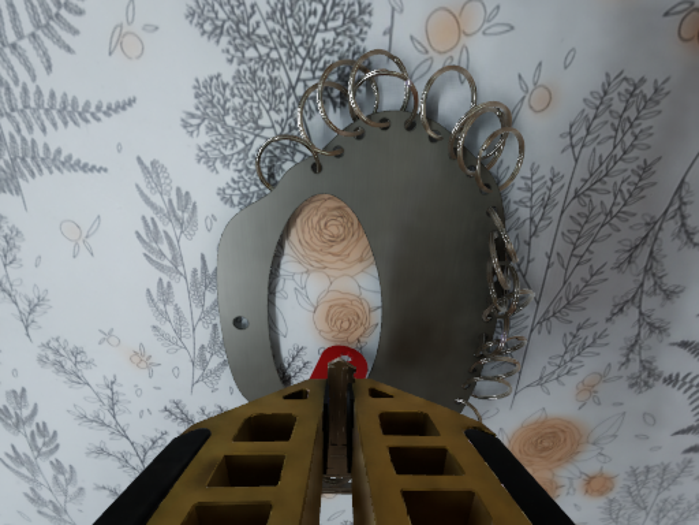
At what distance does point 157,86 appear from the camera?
11.1 centimetres

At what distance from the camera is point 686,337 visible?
16.0 cm

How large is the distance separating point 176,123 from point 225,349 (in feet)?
0.309

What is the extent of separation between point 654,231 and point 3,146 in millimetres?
255

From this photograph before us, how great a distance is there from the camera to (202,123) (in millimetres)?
116

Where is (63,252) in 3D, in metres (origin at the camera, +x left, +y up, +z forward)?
(0.116, 0.004, 0.132)

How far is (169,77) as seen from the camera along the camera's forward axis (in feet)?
0.362

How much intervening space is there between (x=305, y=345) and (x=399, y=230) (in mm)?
70

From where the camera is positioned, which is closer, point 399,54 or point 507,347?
point 399,54

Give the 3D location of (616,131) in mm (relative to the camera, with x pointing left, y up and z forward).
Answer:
(-100, 49, 122)

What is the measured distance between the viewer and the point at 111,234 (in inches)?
5.12

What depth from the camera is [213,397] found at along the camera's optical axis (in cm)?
16.3

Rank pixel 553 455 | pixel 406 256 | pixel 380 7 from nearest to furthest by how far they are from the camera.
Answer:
pixel 380 7 < pixel 406 256 < pixel 553 455

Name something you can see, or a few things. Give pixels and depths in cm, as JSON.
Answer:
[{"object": "grey oval ring", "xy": [434, 341], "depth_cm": 14.8}]

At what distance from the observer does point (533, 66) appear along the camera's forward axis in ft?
0.370

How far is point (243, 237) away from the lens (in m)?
0.127

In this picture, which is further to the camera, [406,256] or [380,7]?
[406,256]

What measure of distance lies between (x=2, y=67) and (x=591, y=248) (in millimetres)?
228
